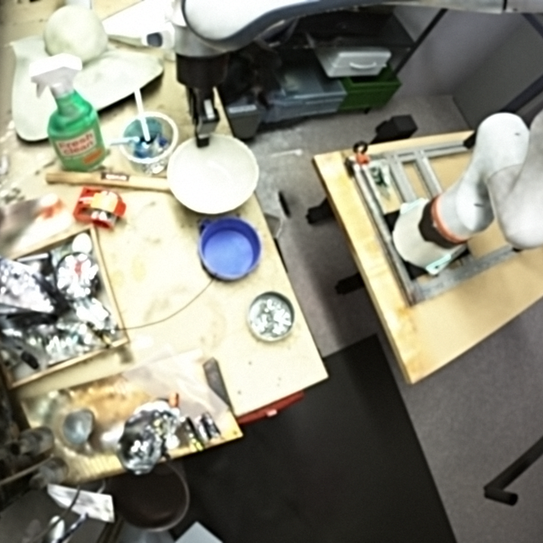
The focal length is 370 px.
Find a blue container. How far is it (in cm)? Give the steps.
Pixel: (227, 249)
Opposite edges: (199, 248), (261, 248)
Size in the image = 261 - 199 = 62 px
Real size ≈ 10.6 cm
Depth = focal length * real size / size in the image = 370 * 10.6 / 62 = 63.3 cm
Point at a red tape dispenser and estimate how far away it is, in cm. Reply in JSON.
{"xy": [105, 207], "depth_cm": 54.2}
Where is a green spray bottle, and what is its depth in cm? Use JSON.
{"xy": [78, 138], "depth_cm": 50.1}
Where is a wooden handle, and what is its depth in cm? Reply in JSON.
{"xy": [63, 176], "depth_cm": 56.4}
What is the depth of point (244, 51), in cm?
45.4
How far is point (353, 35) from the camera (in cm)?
140.3
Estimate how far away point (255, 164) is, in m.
0.575
